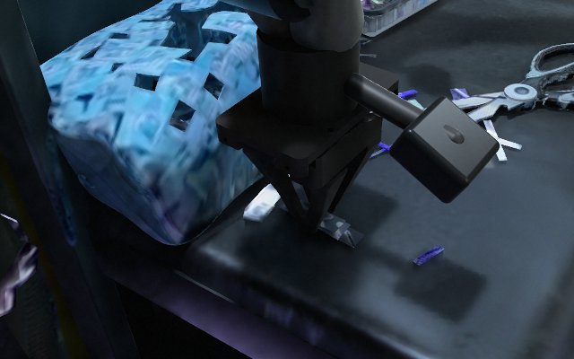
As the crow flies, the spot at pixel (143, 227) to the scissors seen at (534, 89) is thirteen inches.
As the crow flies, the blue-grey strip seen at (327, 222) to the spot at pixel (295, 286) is two inches.
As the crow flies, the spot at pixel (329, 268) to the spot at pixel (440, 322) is three inches.
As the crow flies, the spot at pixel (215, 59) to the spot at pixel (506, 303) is nine inches.
